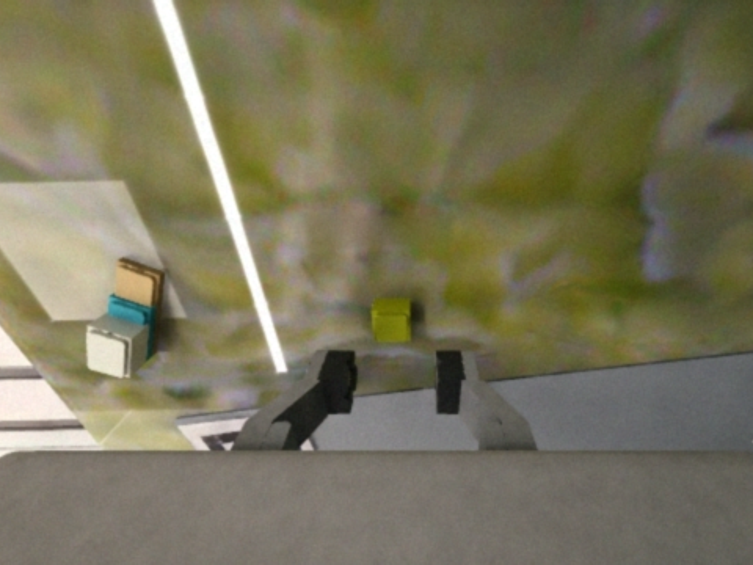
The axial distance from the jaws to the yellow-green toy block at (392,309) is 0.4 in.
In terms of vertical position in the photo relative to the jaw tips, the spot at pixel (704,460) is further down.
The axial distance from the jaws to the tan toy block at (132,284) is 0.5 in.
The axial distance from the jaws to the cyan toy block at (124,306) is 0.4 in.
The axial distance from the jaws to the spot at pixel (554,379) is 0.7 in.
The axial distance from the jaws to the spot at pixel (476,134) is 0.8 in.
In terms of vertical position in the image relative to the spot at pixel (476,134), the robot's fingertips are further down.
